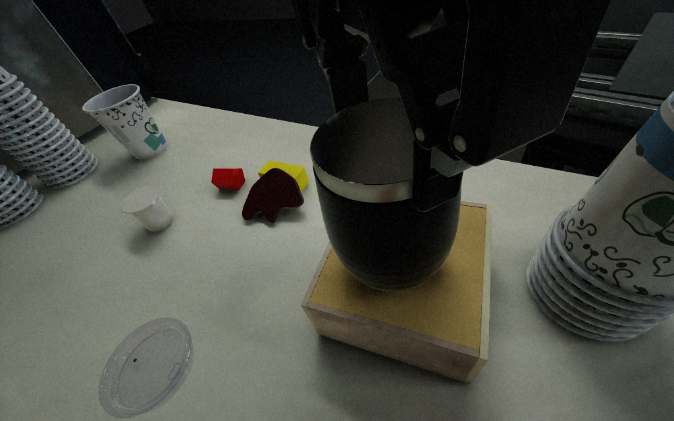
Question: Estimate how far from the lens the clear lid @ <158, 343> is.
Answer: ~10.9 inches.

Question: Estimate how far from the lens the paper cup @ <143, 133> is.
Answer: ~19.7 inches.

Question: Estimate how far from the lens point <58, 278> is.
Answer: ~14.4 inches.

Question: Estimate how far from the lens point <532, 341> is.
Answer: ~9.1 inches.

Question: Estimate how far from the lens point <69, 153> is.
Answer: ~19.5 inches.

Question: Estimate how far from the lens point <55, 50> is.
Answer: ~21.2 inches.

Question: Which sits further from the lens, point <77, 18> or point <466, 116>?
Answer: Point <77, 18>.

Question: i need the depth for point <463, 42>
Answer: ~3.5 inches.

